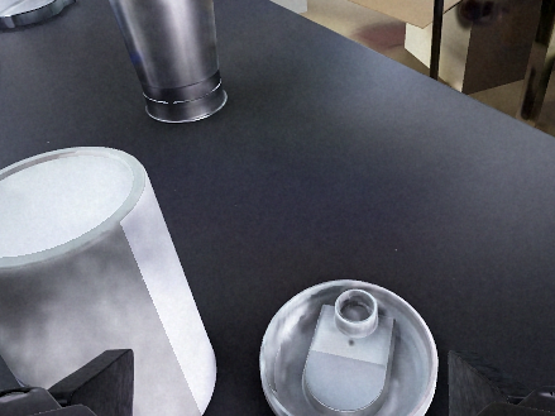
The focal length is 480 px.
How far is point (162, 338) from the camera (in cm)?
19.6
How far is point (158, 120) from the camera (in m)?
0.469
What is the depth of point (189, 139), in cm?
44.2
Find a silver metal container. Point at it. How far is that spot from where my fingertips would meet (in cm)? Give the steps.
Where the fingertips would meet: at (290, 371), depth ≈ 14.3 cm
Silver metal container: at (185, 39), depth ≈ 41.9 cm
Forward = object depth - fingertip depth = 41.9 - 14.3 = 27.6 cm
Right of the fingertips ≈ -9.3 cm
Down from the fingertips ≈ -18.4 cm
Straight-line distance = √(forward² + right² + down²) = √(27.6² + (-9.3)² + (-18.4)²) = 34.5 cm
